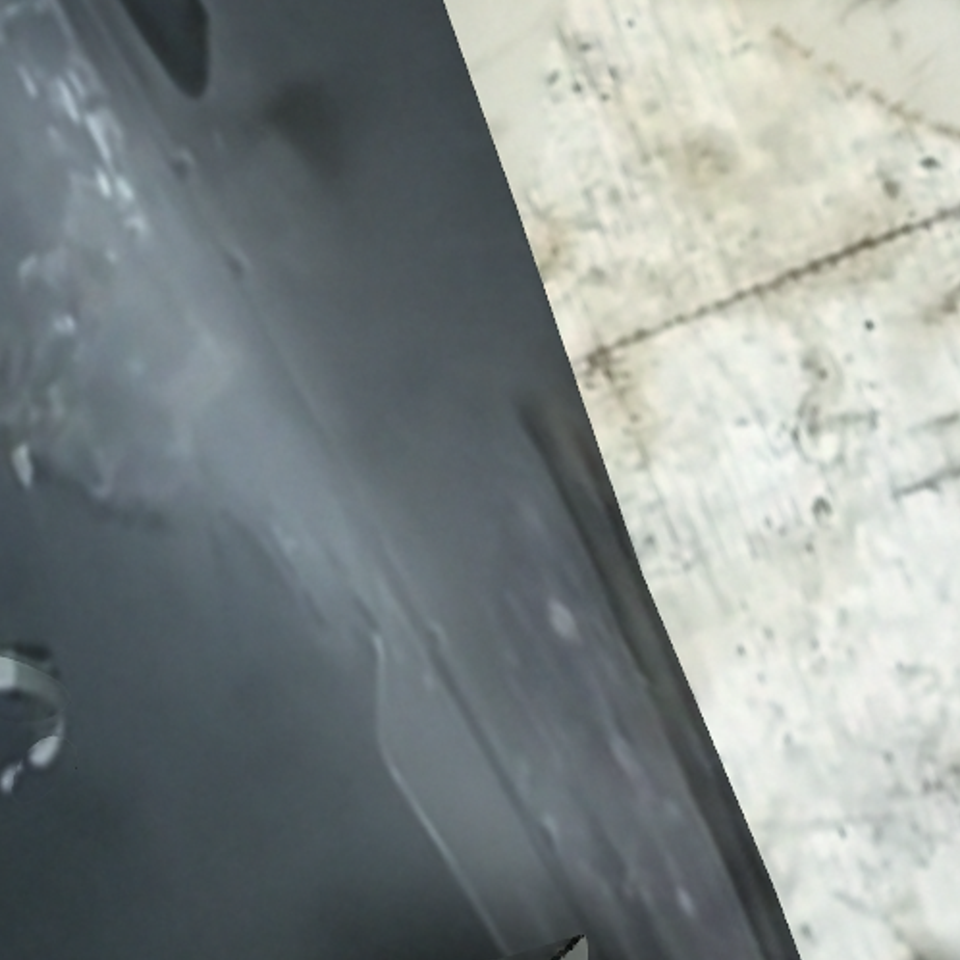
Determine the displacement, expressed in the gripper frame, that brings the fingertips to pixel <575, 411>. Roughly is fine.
4 cm to the left, 7 cm up, 6 cm forward
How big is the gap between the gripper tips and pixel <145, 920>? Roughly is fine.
11 cm
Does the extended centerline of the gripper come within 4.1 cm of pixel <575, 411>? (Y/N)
N
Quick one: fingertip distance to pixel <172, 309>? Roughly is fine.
13 cm
